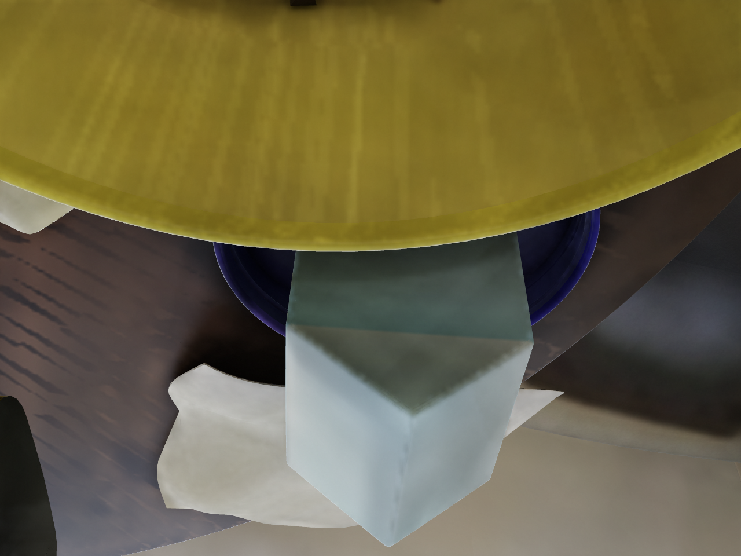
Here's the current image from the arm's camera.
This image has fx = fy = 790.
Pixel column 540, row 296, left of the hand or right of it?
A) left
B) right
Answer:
B) right
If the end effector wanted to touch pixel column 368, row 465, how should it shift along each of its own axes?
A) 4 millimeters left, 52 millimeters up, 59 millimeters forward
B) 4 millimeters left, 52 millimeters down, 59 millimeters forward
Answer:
B) 4 millimeters left, 52 millimeters down, 59 millimeters forward
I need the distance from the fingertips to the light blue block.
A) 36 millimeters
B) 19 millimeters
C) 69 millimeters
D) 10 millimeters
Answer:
C) 69 millimeters
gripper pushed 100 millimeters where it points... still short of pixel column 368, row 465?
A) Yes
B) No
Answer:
B) No
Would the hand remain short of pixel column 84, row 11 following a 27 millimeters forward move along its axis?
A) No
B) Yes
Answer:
B) Yes
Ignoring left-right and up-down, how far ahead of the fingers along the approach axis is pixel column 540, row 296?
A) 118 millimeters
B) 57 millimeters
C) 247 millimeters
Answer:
A) 118 millimeters
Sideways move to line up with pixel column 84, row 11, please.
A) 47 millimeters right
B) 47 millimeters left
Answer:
B) 47 millimeters left
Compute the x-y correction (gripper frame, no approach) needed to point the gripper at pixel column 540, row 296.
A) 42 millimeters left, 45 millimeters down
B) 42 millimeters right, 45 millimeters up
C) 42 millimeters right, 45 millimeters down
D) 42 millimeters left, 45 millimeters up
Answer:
C) 42 millimeters right, 45 millimeters down
